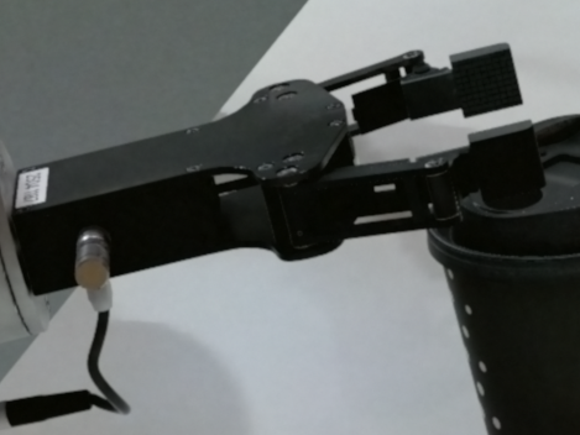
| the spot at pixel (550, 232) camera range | 114 cm |
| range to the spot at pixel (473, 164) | 103 cm |
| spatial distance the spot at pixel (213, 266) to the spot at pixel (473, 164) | 39 cm |
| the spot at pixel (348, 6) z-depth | 167 cm |
